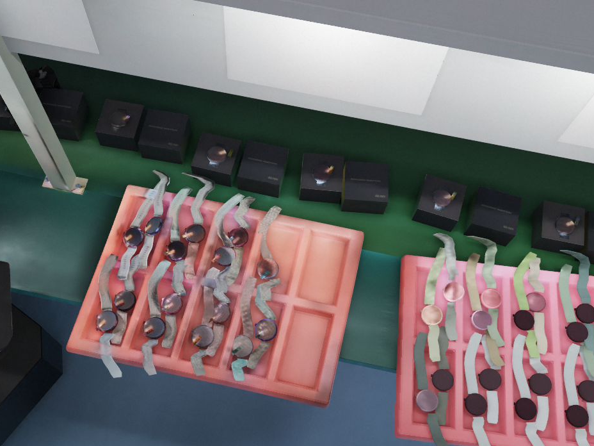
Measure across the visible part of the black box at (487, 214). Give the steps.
True size ≈ 11.0 cm
Edges: (468, 209), (517, 223)
Apparent size = √((517 − 468)² + (223 − 209)²) = 51 px
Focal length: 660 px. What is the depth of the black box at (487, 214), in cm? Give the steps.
Depth = focal length × true size / apparent size = 660 × 11.0 / 51 = 142.4 cm
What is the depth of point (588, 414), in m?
1.289
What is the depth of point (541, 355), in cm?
132.2
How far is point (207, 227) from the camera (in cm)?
143.2
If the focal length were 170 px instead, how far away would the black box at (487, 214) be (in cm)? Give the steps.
Depth = focal length × true size / apparent size = 170 × 11.0 / 51 = 36.7 cm
